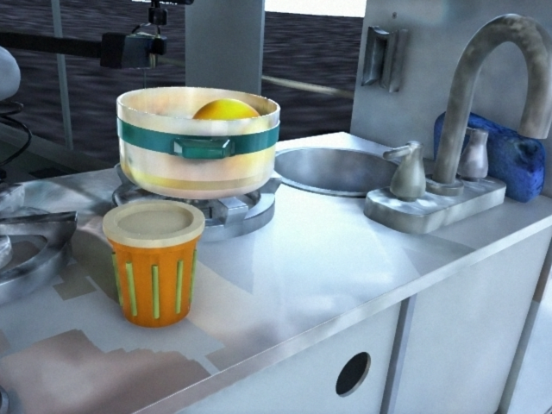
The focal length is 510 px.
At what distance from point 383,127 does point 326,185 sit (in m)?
0.110

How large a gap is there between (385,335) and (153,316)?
0.559ft

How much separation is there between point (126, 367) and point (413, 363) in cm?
24.5

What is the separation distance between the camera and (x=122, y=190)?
41.5 centimetres

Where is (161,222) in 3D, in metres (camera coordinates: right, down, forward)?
(-0.060, 0.008, 0.268)

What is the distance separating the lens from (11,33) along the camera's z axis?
126.8 centimetres

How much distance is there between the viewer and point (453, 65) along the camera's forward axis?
0.553 meters

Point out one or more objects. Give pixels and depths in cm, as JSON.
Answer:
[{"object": "orange tub", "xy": [150, 290], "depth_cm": 25.6}, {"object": "cream pot", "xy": [238, 154], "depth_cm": 35.2}]

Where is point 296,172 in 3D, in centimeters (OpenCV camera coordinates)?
(2.4, -4.1, 59.8)

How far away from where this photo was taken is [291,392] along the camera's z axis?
0.303m

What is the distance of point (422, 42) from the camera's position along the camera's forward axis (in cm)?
57.7

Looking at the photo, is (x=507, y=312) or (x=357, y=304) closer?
(x=357, y=304)

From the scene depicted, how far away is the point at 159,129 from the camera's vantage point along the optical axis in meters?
0.338

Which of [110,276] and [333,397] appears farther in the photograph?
[333,397]

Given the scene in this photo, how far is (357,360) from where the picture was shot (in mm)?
400

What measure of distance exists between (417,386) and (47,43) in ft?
3.913

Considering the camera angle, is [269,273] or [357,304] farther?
[269,273]

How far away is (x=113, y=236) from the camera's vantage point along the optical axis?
0.802ft
